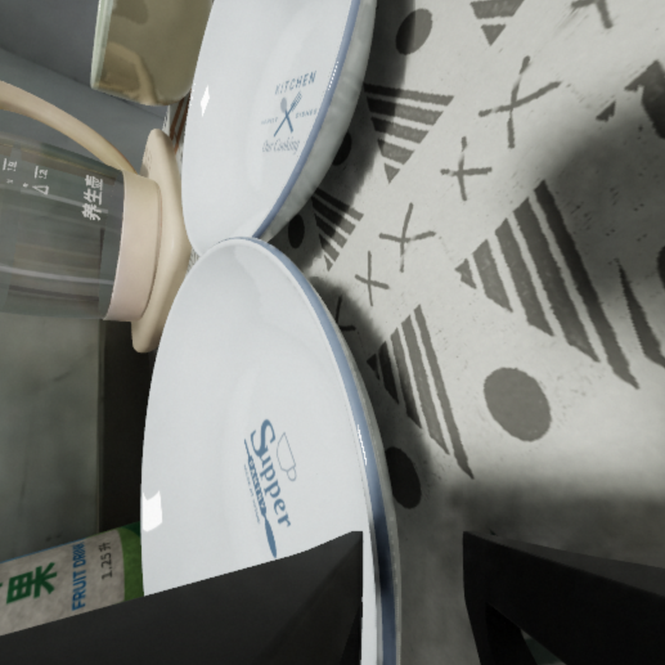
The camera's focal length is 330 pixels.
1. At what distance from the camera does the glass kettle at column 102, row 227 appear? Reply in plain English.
Approximately 10.1 inches.
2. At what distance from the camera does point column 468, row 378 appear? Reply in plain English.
Approximately 3.4 inches.
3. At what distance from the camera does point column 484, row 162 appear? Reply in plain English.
Approximately 3.5 inches.
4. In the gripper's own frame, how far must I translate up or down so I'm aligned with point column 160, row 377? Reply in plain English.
The up/down move of the end effector in its own frame that lines it up with point column 160, row 377 is 1.4 inches up.
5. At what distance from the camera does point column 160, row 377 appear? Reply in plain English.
Approximately 7.5 inches.
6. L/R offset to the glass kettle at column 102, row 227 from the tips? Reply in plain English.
That's 8.7 inches to the left.
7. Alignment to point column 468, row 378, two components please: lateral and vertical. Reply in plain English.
Translate 0.6 inches to the right and 1.6 inches up.
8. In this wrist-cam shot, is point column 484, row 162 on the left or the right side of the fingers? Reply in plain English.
Right, judging by the image.
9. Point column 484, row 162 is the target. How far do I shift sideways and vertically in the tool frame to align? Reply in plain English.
To center point column 484, row 162 on the tool axis, the gripper moves 0.8 inches to the right and 3.9 inches up.
